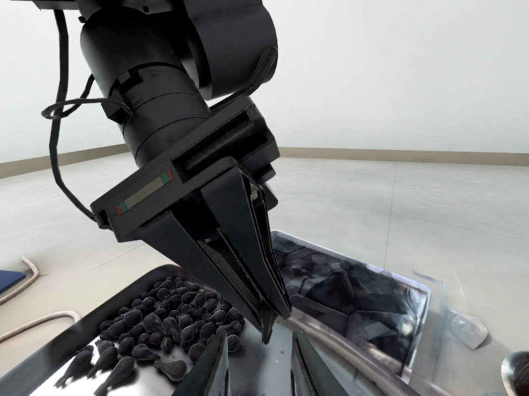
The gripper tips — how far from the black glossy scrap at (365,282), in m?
0.413 m.

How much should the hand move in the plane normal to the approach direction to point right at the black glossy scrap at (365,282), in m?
Right: 0.215 m / down: 0.180 m.

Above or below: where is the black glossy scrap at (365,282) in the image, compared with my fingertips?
Above.

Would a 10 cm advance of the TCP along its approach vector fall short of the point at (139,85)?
No.

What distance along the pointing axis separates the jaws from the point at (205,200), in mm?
23 mm.

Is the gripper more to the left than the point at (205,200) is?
No.

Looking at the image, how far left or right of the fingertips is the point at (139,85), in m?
Left: 0.064 m.

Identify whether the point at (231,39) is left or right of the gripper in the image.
Left.

